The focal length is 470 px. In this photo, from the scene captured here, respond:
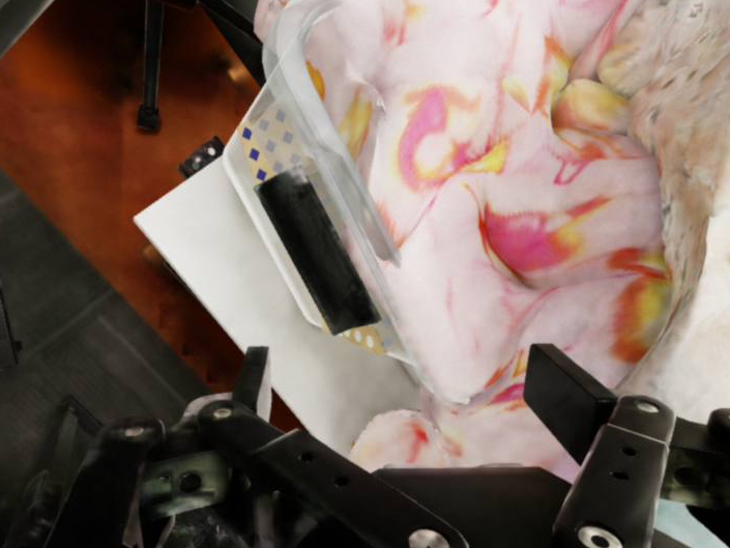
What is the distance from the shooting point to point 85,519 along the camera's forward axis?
73 mm

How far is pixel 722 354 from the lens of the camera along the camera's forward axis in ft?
0.557

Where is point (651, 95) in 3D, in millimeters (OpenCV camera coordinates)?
(143, -89, 258)

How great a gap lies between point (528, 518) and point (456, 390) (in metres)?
0.213

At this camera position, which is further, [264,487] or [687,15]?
[687,15]

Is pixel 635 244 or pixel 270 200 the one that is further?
pixel 270 200

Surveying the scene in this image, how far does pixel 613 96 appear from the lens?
0.927 ft

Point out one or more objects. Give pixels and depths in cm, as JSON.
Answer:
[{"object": "blue diamond patterned box", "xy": [260, 161], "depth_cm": 38.6}, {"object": "translucent plastic bin", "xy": [316, 217], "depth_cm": 30.8}]

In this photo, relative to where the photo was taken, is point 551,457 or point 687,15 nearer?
point 687,15

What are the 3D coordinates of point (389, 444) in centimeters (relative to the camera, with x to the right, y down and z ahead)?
(2.1, 15.8, 42.8)

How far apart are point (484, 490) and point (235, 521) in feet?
0.182

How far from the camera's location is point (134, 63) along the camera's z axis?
3.558 feet

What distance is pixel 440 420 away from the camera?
13.22 inches

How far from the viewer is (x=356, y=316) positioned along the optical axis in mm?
323

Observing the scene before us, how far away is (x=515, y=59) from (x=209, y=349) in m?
1.034

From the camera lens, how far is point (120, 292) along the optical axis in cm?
105.3

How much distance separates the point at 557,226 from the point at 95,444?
0.273 m

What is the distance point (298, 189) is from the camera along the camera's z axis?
30.6 centimetres
